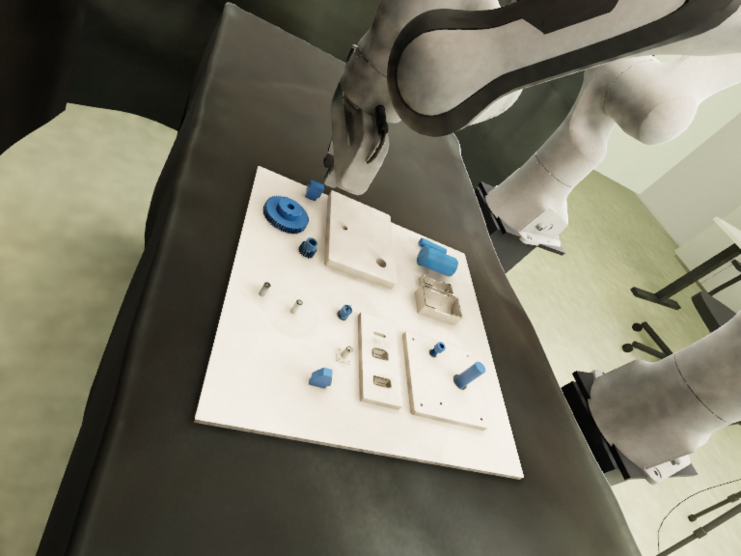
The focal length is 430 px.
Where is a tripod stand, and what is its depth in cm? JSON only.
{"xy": [699, 533], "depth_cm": 146.5}
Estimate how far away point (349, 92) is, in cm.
48.8
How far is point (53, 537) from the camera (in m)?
0.346
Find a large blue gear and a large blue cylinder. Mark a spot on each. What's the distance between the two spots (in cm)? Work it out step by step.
Large blue gear: at (288, 212), depth ≈ 55.9 cm
Large blue cylinder: at (432, 256), depth ≈ 65.5 cm
Offset in the image plane ≈ 20.9 cm
Depth offset = 65.5 - 55.9 = 9.6 cm
Straight-line distance = √(offset in the image plane² + depth offset²) = √(20.9² + 9.6²) = 23.0 cm
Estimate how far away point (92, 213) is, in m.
1.307
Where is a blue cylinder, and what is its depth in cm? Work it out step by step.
Position in the image: (458, 379)
Edges: (456, 384), (484, 364)
Size in pixels = √((484 - 456)² + (384 - 364)²) = 34 px
Physical size ≈ 4.4 cm
Distance from the camera = focal length × physical size / size in pixels = 430 × 4.4 / 34 = 55.6 cm
